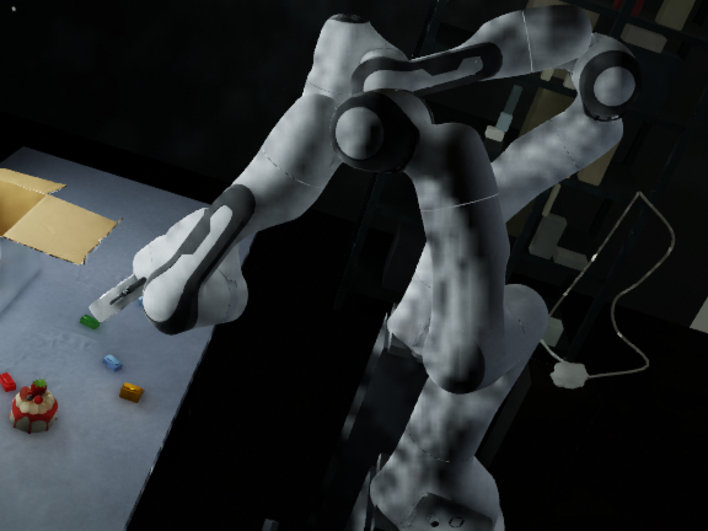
1. As seen in the photo, which lies farther from the camera: the spot at (558, 433) or the strawberry cake at (41, 409)?
A) the spot at (558, 433)
B) the strawberry cake at (41, 409)
A
2. If I'm looking through this camera, how far away is the spot at (487, 290)?
A) 0.51 m
B) 2.37 m
C) 1.10 m
C
3. In terms of depth, which comes first from the camera: the spot at (607, 69) or the spot at (197, 251)?
A) the spot at (607, 69)
B) the spot at (197, 251)
B
4. How much extra distance from the camera does the spot at (376, 69) have compared with the spot at (291, 172)?
A) 0.83 m
B) 0.23 m
C) 0.43 m
B
5. How far away does the spot at (84, 271) sit from the point where this was shot?
A) 3.13 m
B) 0.85 m
C) 6.02 m
D) 1.63 m
D
